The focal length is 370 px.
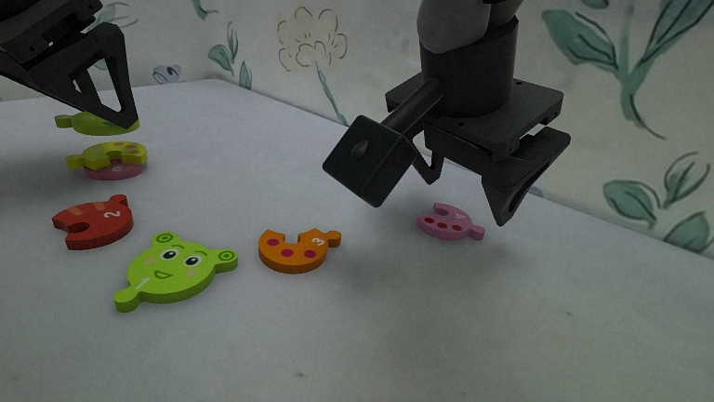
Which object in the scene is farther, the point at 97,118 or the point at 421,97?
the point at 97,118

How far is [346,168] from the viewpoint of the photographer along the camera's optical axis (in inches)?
8.29

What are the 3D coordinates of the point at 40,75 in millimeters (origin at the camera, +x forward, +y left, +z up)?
(229, 198, 78)

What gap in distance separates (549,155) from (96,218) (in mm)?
308

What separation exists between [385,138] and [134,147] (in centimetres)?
26.4

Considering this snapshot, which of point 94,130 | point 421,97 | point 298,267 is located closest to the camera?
point 421,97

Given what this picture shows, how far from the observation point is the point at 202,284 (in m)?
0.220

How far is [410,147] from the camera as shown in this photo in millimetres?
205

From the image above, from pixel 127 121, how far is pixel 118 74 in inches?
1.63

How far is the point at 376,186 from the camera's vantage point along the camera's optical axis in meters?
0.203

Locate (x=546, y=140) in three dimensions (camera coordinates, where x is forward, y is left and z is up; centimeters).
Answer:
(23.2, -12.0, 3.8)

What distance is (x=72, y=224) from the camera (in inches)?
9.79

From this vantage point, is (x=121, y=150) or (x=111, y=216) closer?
(x=111, y=216)

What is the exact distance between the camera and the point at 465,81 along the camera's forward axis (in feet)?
0.696

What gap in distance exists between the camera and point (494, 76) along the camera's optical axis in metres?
0.211

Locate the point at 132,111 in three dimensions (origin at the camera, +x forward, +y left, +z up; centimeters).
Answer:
(30.6, 18.7, 7.5)

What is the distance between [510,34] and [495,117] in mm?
46

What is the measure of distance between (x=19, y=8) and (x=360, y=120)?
220mm

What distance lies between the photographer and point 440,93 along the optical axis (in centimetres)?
22.0

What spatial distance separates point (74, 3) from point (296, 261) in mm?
213

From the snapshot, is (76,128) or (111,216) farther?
(76,128)

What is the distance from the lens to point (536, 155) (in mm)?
224

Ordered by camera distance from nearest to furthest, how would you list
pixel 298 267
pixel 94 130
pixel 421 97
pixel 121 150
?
pixel 421 97, pixel 298 267, pixel 94 130, pixel 121 150
